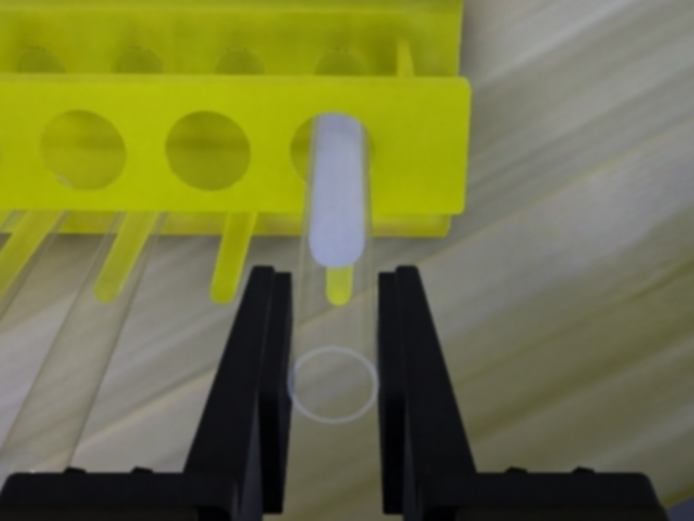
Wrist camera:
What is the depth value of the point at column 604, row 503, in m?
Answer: ~0.116 m
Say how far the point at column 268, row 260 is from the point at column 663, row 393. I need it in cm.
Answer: ~16.0 cm
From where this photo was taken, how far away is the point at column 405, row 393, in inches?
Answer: ~5.9 in
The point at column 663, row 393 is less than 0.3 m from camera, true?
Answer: no
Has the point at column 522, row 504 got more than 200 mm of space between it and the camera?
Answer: no
